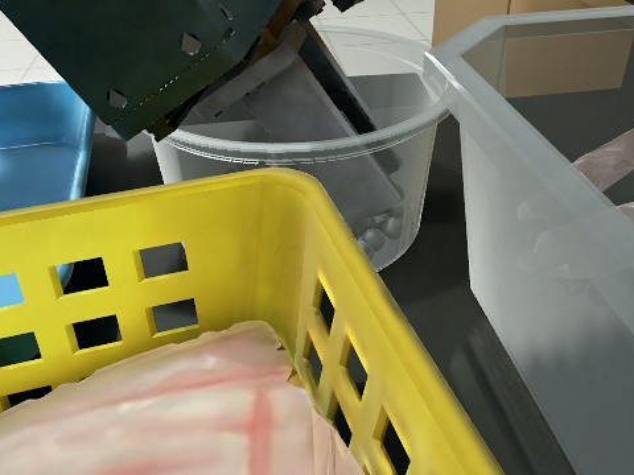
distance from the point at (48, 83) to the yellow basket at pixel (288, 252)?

About 22.9 centimetres

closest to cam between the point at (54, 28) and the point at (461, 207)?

The point at (54, 28)

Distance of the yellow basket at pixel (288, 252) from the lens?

About 14.7 centimetres

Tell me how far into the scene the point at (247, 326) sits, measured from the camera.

About 15.5 centimetres

